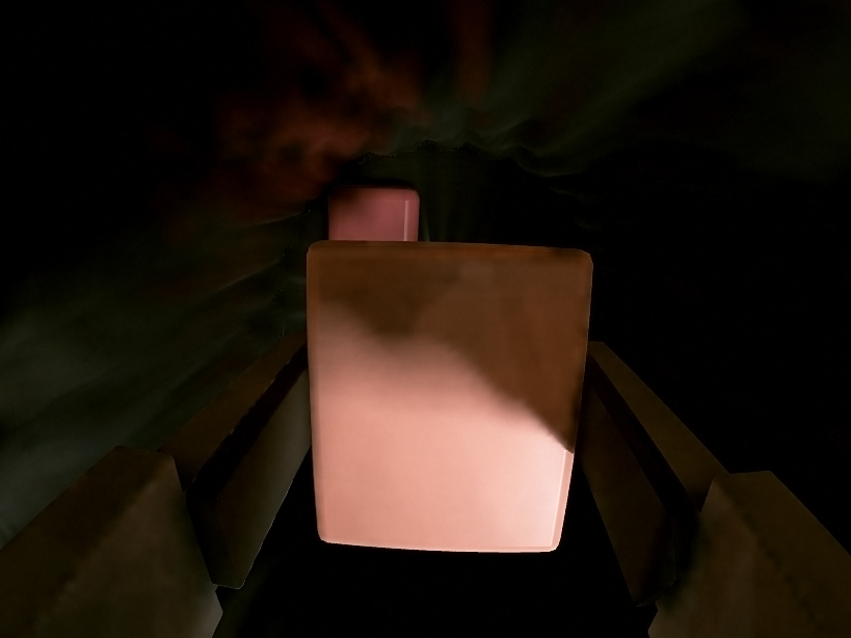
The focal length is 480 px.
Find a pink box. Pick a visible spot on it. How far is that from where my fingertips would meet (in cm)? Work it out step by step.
Where the fingertips would meet: pixel (445, 374), depth ~ 8.1 cm
Pink box: pixel (424, 395), depth ~ 6.6 cm
Forward = object depth - fingertip depth = 6.6 - 8.1 = -1.5 cm
Right of the fingertips ~ -0.4 cm
Down from the fingertips ~ 0.2 cm
Total distance = sqrt(forward**2 + right**2 + down**2) = sqrt((-1.5)**2 + (-0.4)**2 + 0.2**2) = 1.6 cm
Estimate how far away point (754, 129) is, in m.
0.077
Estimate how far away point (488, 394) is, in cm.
6.6
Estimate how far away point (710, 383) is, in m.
0.155
